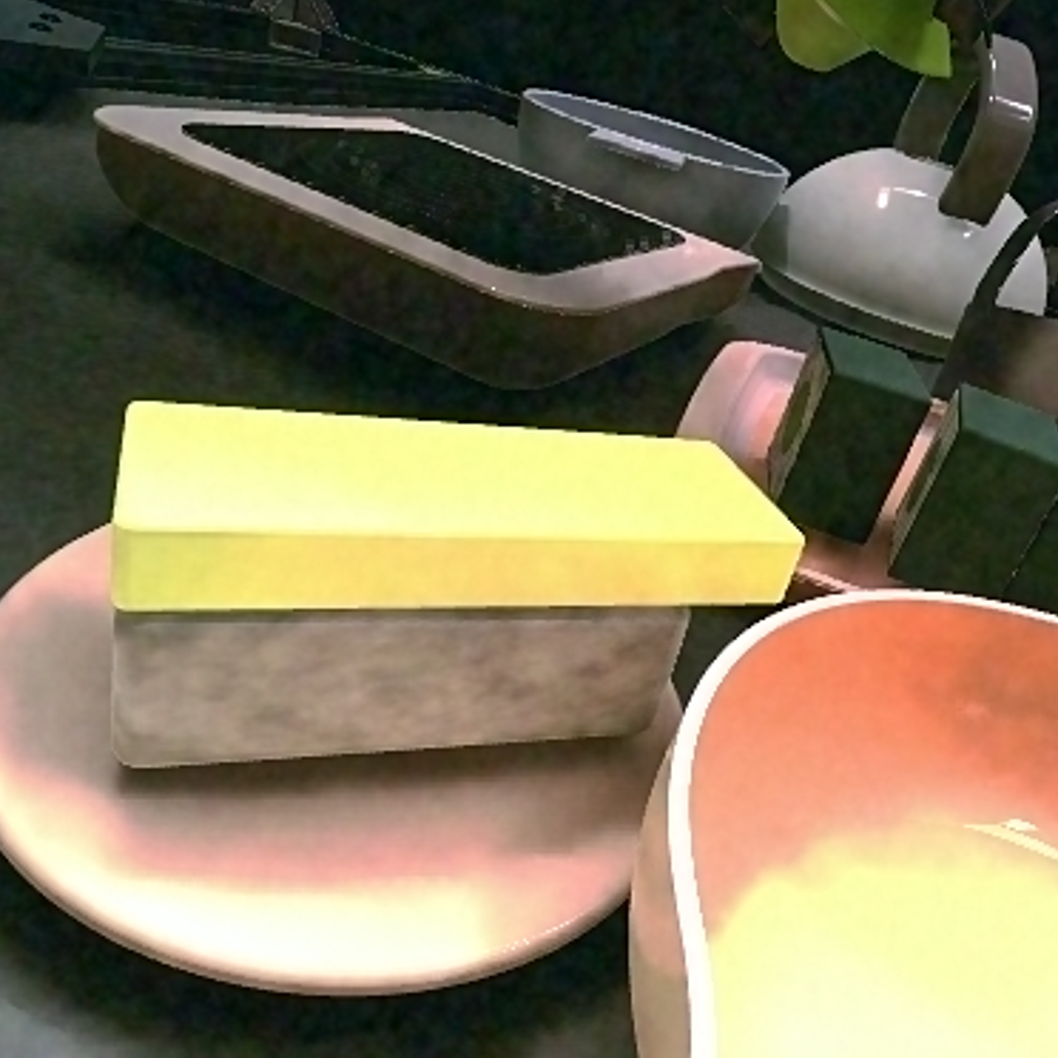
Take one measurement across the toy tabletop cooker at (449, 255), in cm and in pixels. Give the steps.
Physical size ~ 15.0 cm
Opposite edges: (93, 119), (659, 335)
Size in the image = sqrt((659 - 93)**2 + (335 - 119)**2) = 606 px
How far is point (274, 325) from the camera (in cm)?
23.6
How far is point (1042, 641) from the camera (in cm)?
13.7
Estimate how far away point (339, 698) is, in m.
0.102
